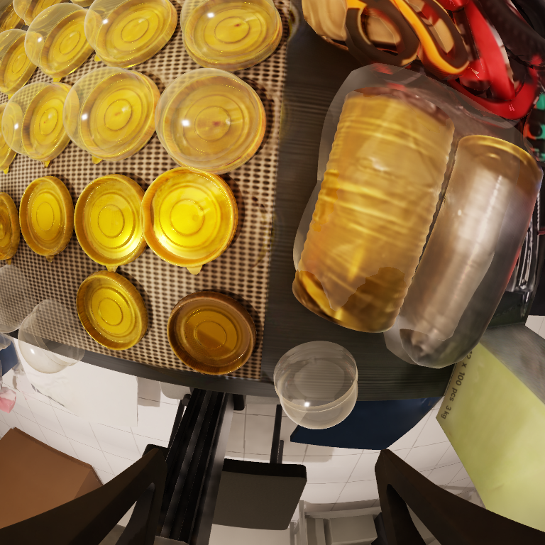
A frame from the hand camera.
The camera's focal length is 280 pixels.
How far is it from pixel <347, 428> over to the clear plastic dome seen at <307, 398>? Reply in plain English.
The vector from pixel <347, 428> to the clear plastic dome seen at <307, 398> has a length of 53.9 cm.
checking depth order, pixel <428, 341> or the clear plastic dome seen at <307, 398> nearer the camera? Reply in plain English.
Out of pixel <428, 341> and the clear plastic dome seen at <307, 398>, closest to the camera is pixel <428, 341>.
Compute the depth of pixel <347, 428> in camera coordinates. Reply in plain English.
From where the picture was taken, pixel <347, 428> is about 59.0 cm away.
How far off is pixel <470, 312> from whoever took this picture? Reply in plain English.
By my estimate, pixel <470, 312> is 13.0 cm from the camera.
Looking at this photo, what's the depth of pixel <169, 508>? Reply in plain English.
The z-distance from the camera to pixel <169, 508> is 33.0 cm.
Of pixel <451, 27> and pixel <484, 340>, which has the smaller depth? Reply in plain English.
In this photo, of pixel <451, 27> and pixel <484, 340>, the one closer to the camera is pixel <451, 27>.
